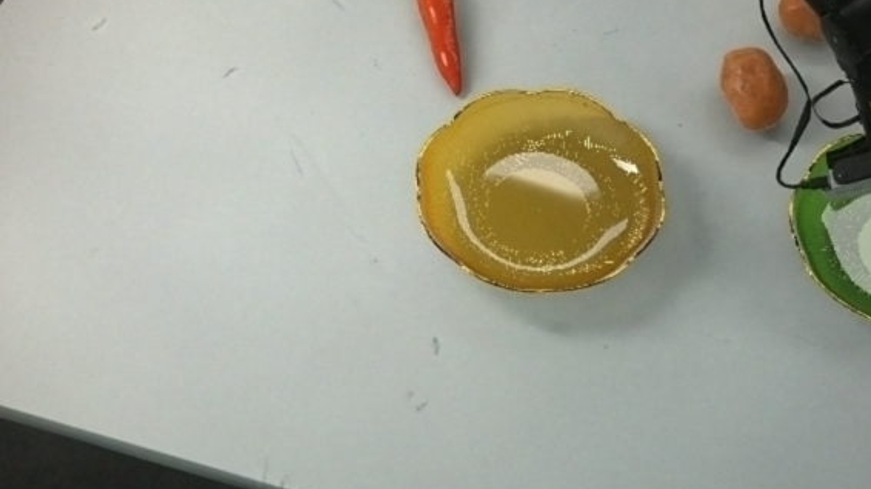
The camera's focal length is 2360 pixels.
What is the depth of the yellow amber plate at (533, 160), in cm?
232.2
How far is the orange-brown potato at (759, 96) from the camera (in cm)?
244.3
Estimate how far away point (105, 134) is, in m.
2.370
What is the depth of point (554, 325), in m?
2.272
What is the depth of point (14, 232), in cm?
230.0
